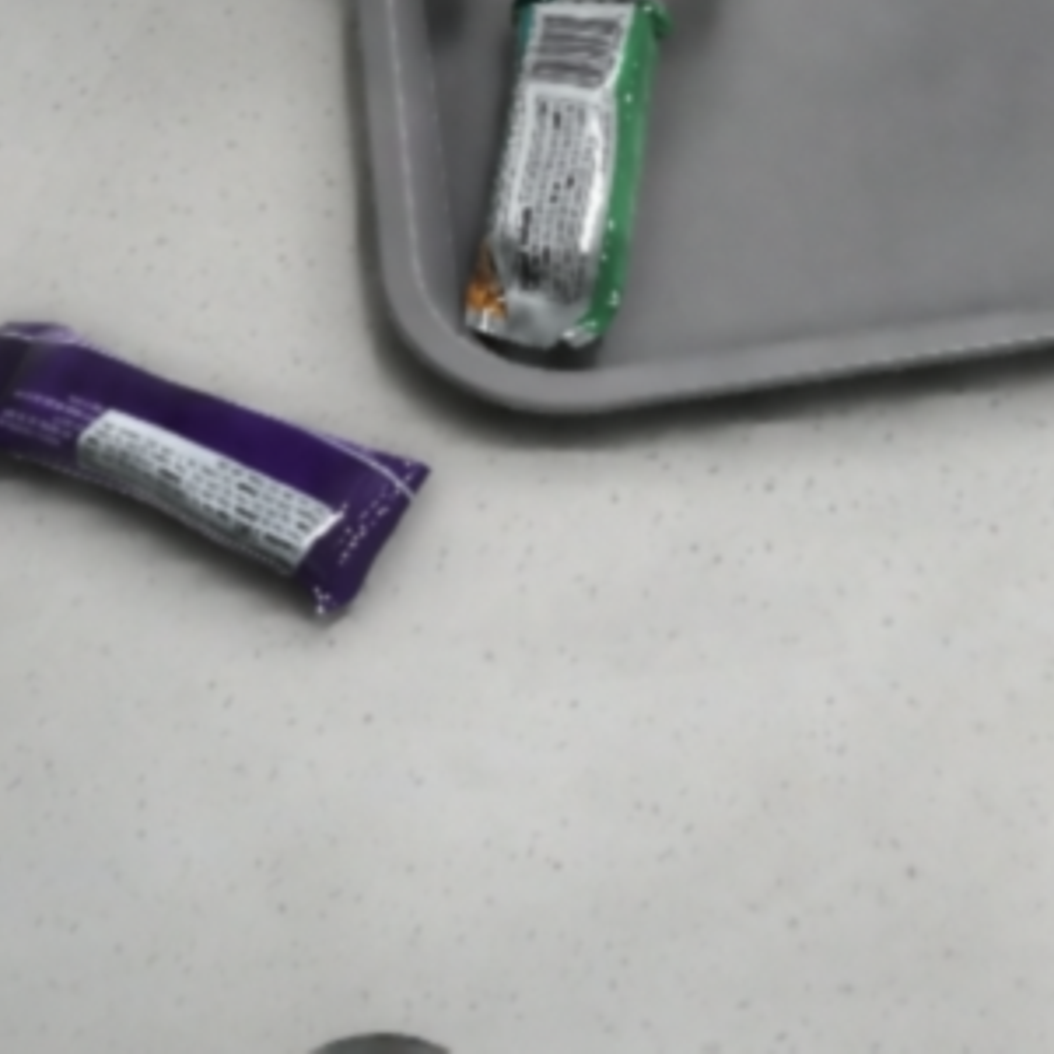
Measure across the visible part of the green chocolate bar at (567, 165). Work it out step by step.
True size ≈ 4.1 cm
Opposite edges: (501, 154), (640, 179)
Size in the image = √((640 - 501)² + (179 - 154)²) = 141 px
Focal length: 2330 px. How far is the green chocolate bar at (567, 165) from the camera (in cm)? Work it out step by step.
Depth = focal length × true size / size in the image = 2330 × 4.1 / 141 = 67.8 cm
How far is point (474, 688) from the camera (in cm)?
59.4
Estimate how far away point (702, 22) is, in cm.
73.6
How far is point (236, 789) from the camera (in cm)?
57.9
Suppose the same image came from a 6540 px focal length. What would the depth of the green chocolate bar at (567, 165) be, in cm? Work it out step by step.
Depth = focal length × true size / size in the image = 6540 × 4.1 / 141 = 190.2 cm
